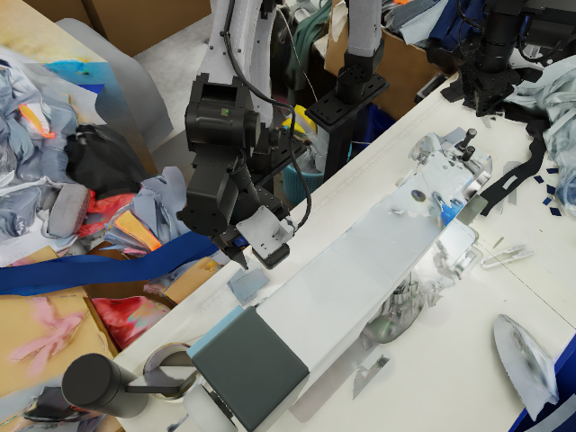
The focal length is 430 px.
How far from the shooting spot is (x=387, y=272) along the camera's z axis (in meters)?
0.559

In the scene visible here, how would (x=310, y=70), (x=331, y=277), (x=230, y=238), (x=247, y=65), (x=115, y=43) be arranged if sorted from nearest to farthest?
(x=247, y=65)
(x=331, y=277)
(x=230, y=238)
(x=310, y=70)
(x=115, y=43)

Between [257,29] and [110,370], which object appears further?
[257,29]

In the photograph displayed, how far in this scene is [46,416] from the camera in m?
0.679

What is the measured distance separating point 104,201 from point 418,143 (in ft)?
2.419

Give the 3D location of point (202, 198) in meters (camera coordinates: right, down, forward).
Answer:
(-0.097, -0.020, 0.481)

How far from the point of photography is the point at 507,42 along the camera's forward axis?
709mm

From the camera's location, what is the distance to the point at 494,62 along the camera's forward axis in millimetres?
738

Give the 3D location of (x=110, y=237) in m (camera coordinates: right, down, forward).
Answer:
(-0.333, 0.040, 0.798)

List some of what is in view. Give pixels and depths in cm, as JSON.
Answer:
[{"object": "sewing machine", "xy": [319, 343], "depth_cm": 51.1}, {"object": "yellow-orange strip", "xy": [144, 234], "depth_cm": 82.4}, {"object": "grey-blue fabric rectangle", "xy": [249, 288], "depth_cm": 77.9}, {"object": "black cloth", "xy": [100, 144], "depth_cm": 108.3}]

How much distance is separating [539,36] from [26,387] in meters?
1.017

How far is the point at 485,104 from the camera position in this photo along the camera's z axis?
0.806 meters

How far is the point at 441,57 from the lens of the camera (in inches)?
40.90

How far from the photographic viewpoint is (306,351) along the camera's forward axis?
1.660ft

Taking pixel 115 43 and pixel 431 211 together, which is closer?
pixel 431 211

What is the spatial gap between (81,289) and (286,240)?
480 millimetres

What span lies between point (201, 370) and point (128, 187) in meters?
0.674

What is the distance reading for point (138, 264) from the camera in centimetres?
80.8
